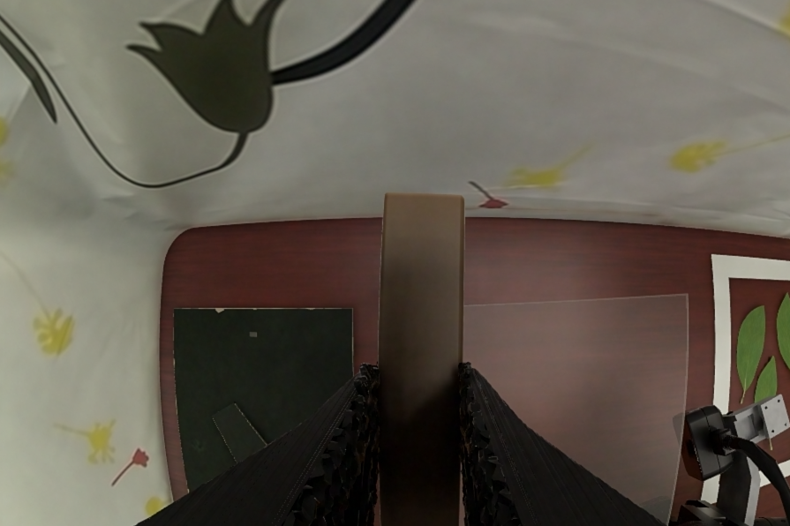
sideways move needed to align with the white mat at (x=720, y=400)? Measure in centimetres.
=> 30.5 right
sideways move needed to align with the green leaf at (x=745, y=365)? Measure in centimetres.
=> 34.6 right
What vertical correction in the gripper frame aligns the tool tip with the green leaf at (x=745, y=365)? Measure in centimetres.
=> 16.1 down
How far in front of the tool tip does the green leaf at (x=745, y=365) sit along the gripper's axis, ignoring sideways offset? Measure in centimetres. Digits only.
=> 16.1
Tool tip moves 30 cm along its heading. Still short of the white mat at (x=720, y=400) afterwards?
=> no
